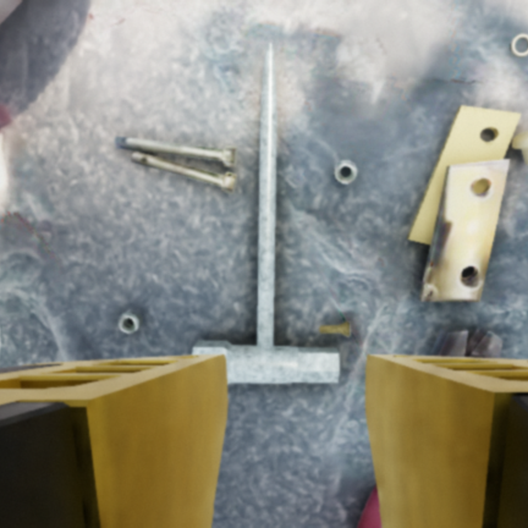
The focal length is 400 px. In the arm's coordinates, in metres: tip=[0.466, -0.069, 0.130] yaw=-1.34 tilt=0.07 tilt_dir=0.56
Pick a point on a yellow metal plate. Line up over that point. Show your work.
Yellow metal plate: pixel (461, 130)
Spot straight below the gripper: (301, 282)
Gap right in the picture ≈ 0.072 m
Gap up in the picture ≈ 0.071 m
Picture right, in the arm's axes = (cos(yaw), sin(yaw)) = (cos(-1.34), sin(-1.34)) = (0.229, -0.973)
Picture up, in the arm's axes = (-sin(yaw), cos(yaw)) = (0.973, 0.229)
Move = gap right × picture right + gap up × picture up = 0.072 × (0.229, -0.973) + 0.071 × (0.973, 0.229) = (0.086, -0.054) m
New position = tip + move = (0.466, -0.069) + (0.086, -0.054) = (0.552, -0.123) m
Length of the move = √(0.086² + (-0.054)²) = 0.102 m
Lined up to begin with (within 0.02 m)? 0.102 ≥ 0.02, so no
